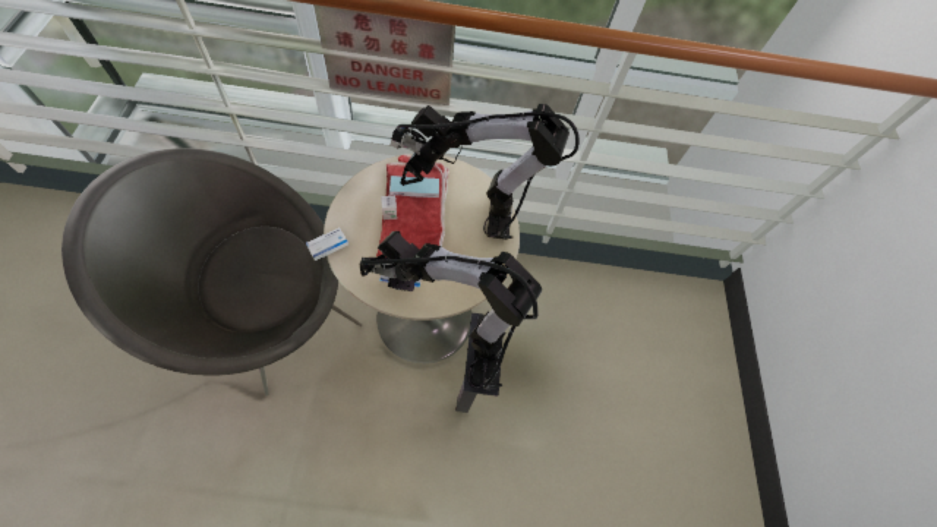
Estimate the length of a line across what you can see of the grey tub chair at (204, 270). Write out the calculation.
Physical size ≈ 77.5 cm
Endpoints: (123, 161), (274, 362)
Size in pixels = √((274 - 123)² + (362 - 161)²) = 251 px
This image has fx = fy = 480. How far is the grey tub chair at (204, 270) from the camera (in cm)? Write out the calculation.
Depth = focal length · physical size / size in pixels = 480 · 77.5 / 251 = 148.2 cm
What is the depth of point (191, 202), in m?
1.663
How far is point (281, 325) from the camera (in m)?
1.633
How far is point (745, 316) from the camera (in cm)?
216.6
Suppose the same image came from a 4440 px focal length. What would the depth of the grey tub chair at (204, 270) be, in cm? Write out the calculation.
Depth = focal length · physical size / size in pixels = 4440 · 77.5 / 251 = 1370.9 cm
